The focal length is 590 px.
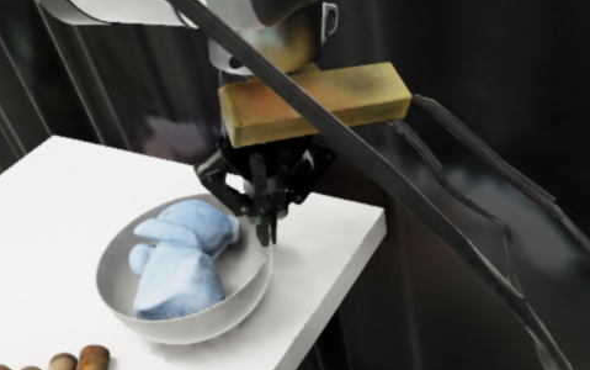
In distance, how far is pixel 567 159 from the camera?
2.305ft

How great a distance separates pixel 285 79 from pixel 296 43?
280mm

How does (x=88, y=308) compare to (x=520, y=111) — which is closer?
(x=88, y=308)

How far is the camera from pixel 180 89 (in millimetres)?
1064

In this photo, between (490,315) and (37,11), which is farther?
(37,11)

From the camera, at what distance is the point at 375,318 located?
115.3 cm

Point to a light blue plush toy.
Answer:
[185,252]

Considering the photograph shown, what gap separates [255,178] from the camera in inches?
19.88

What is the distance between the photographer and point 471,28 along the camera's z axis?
70.4 cm

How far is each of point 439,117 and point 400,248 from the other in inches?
21.68

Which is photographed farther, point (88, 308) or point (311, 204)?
point (311, 204)

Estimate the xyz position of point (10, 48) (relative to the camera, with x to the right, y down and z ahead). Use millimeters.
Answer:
(-634, -303, 1273)

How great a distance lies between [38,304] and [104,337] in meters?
0.11

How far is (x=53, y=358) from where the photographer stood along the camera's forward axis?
522 mm

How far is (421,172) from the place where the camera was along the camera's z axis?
83.1cm

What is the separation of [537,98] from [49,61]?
3.317ft

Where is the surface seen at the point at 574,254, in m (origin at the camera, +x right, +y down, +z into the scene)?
(0.354, 0.090, 0.777)

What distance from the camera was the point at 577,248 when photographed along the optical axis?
0.77 metres
